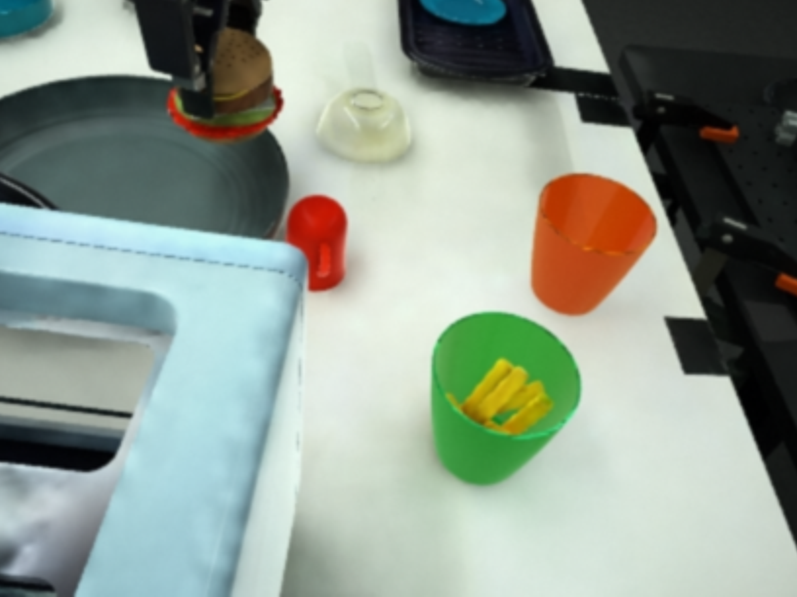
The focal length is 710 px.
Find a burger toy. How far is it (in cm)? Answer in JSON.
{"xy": [251, 112], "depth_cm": 48.3}
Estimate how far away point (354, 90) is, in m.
0.608
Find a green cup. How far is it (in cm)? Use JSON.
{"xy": [460, 369], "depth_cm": 41.1}
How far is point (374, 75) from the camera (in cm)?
69.7
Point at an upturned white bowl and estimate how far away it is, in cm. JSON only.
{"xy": [346, 123], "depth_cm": 58.3}
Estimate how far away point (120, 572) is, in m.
0.155
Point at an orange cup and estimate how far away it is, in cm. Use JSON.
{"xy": [567, 274], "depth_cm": 46.2}
